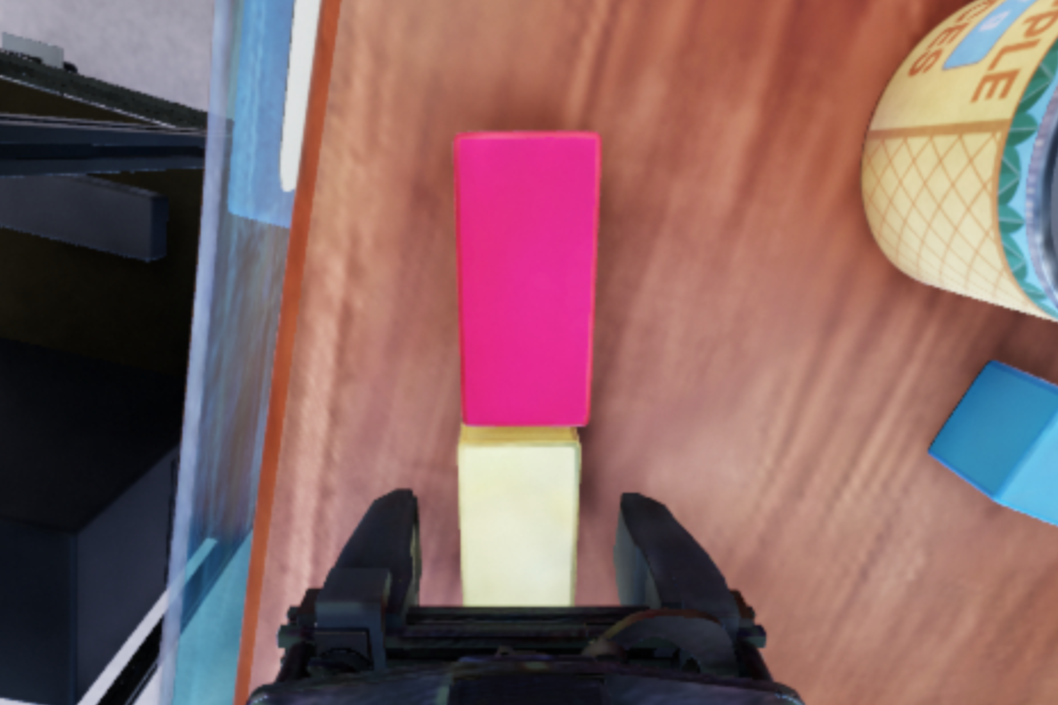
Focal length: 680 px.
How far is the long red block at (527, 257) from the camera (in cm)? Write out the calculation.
Actual span ≈ 6.1 cm
Edge pixels: (527, 130), (527, 426)
Span in the image = 426 - 130 = 296 px
Distance from the camera = focal length × actual span / span in the image = 680 × 6.1 / 296 = 14.0 cm
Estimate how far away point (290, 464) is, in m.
0.190
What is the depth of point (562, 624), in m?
0.146
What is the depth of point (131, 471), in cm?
53.2
